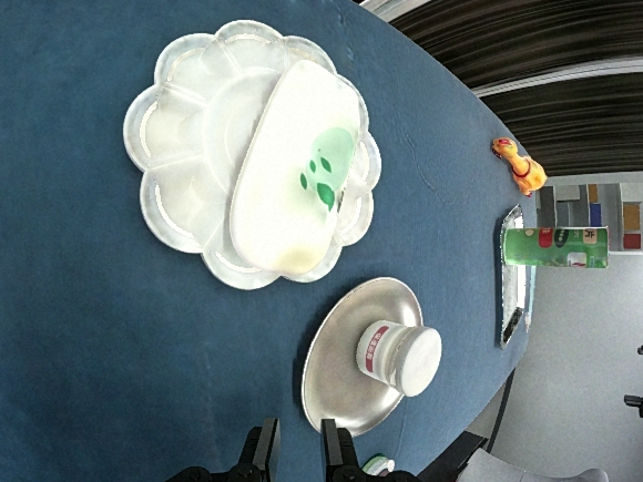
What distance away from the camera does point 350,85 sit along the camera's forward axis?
0.639 feet

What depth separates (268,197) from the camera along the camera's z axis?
0.126 m

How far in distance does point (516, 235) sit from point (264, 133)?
1.570ft

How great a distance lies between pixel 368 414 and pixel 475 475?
50.9cm

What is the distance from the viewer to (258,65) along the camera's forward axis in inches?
6.10

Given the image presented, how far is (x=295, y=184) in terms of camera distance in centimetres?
13.3

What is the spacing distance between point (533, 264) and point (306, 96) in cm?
48.2

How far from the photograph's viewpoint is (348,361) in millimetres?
208

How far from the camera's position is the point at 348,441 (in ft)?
0.354

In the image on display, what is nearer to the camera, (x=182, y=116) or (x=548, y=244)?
(x=182, y=116)

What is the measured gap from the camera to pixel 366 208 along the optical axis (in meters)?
0.205

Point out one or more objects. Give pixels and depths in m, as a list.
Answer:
- small white tub (370, 358): 0.197 m
- yellow rubber chicken (532, 174): 0.466 m
- green chip can (553, 242): 0.365 m
- metal tray (507, 297): 0.472 m

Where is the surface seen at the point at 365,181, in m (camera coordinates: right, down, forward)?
(0.033, -0.045, 0.208)

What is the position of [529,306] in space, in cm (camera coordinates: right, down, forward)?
(57.4, 17.9, 62.7)

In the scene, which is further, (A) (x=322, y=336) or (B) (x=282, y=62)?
(A) (x=322, y=336)

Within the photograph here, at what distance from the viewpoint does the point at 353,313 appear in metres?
0.210

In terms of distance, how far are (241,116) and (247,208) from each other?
6.4cm

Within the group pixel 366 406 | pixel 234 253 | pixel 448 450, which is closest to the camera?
pixel 234 253
